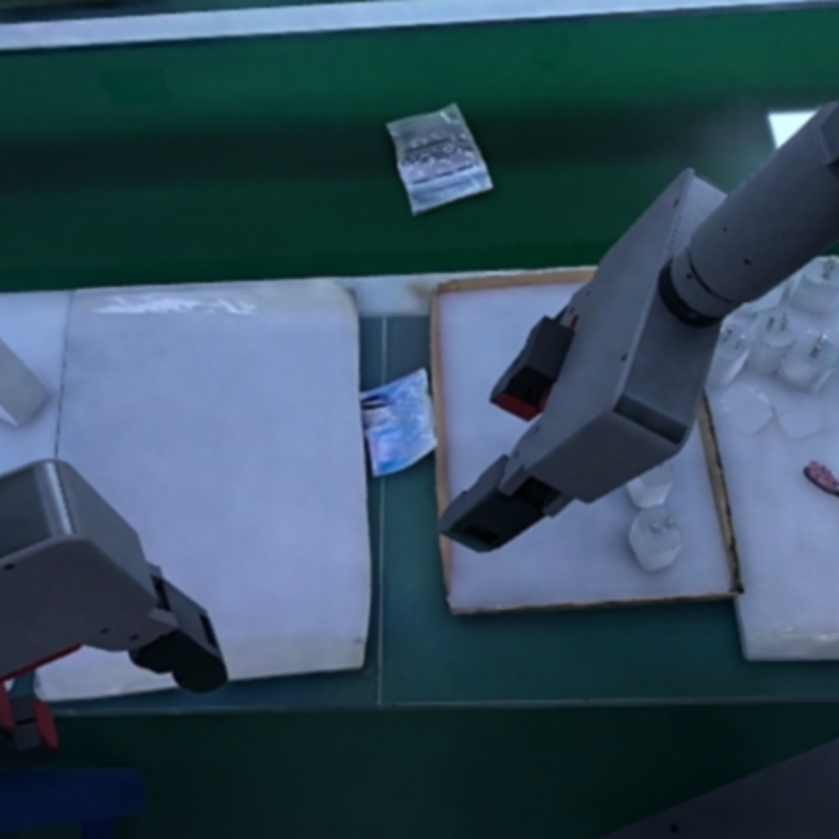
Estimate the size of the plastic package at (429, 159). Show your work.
Actual span ≈ 9.6 cm
Endpoints: (400, 170), (476, 144)
Apparent span = √((476 − 400)² + (170 − 144)²) = 80 px
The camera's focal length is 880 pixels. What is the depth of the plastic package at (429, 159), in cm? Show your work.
Depth = focal length × actual span ÷ apparent span = 880 × 9.6 ÷ 80 = 105.6 cm
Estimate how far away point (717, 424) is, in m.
0.830
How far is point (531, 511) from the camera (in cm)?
58.0
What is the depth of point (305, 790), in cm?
141.3
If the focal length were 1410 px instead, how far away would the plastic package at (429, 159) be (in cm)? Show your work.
Depth = focal length × actual span ÷ apparent span = 1410 × 9.6 ÷ 80 = 169.2 cm
